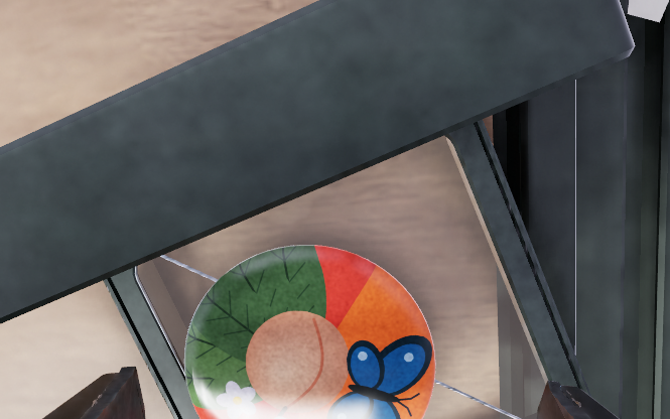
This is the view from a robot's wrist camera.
(1) Work out how far the orange brooch at pixel column 296, row 329 is from the spot at column 267, row 392.
Solution: Around 1.2 centimetres.
(2) Which is the far one, the spot at column 639, row 197 or the spot at column 119, row 328?
Solution: The spot at column 639, row 197.
(3) Give me the depth of the spot at column 275, row 363.
Solution: Around 10.6 centimetres.
(4) Please give distance of the spot at column 275, row 363 from the spot at column 559, row 186.
Solution: Around 6.4 centimetres.
(5) Estimate how far the spot at column 119, row 328 lies from the spot at column 534, row 145 in the physical scene.
Solution: Around 8.8 centimetres.
(6) The spot at column 559, row 186 is how far from the camera?
Solution: Around 12.2 centimetres.
